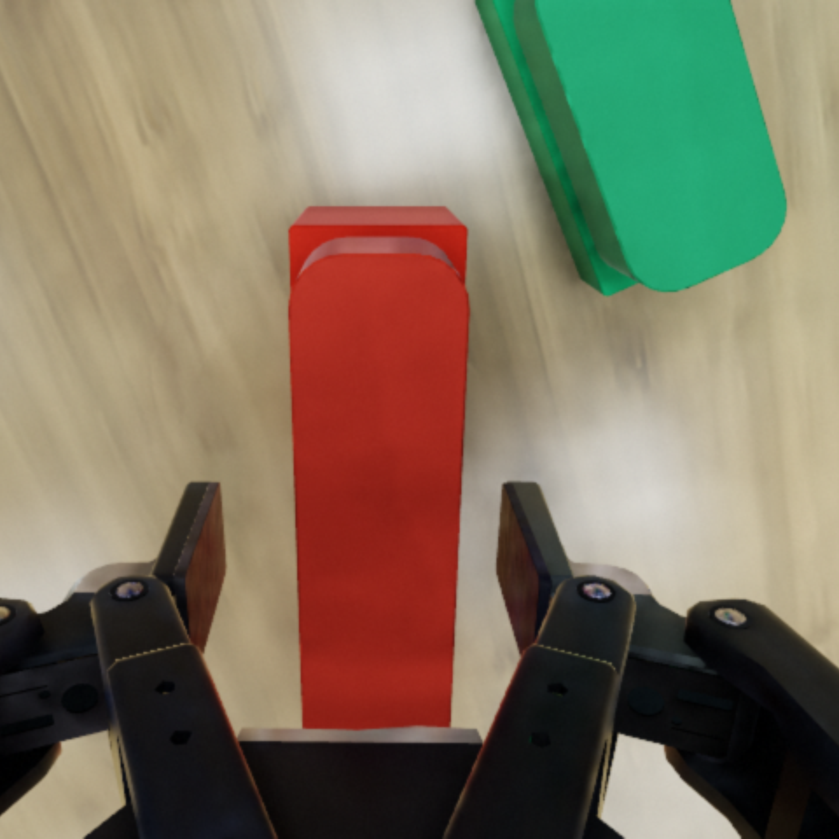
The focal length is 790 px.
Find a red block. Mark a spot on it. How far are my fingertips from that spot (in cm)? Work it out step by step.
Where the fingertips would meet: at (360, 520), depth ~ 17.1 cm
Red block: at (385, 511), depth ~ 13.3 cm
Forward = object depth - fingertip depth = 13.3 - 17.1 = -3.8 cm
Right of the fingertips ~ 0.4 cm
Down from the fingertips ~ -0.6 cm
Distance = sqrt(forward**2 + right**2 + down**2) = sqrt((-3.8)**2 + 0.4**2 + (-0.6)**2) = 3.9 cm
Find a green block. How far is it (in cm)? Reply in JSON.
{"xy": [666, 76], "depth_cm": 12.7}
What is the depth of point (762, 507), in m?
0.20
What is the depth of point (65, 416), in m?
0.19
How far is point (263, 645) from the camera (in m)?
0.21
